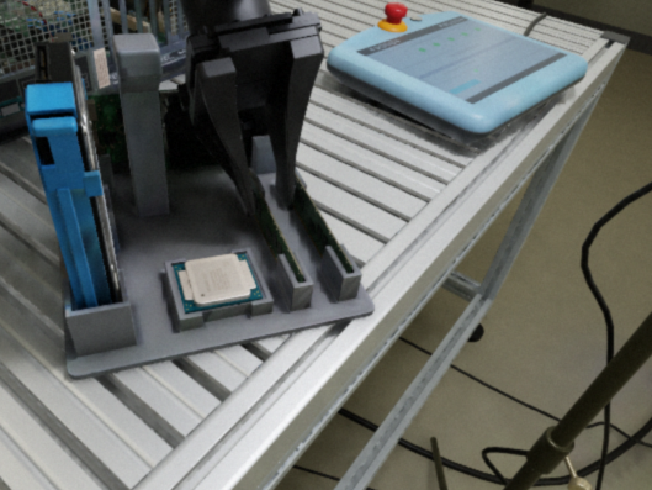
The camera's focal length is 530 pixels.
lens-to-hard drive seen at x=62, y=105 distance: 237 millimeters
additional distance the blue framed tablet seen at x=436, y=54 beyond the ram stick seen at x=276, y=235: 253 millimeters
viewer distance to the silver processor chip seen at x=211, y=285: 352 millimeters
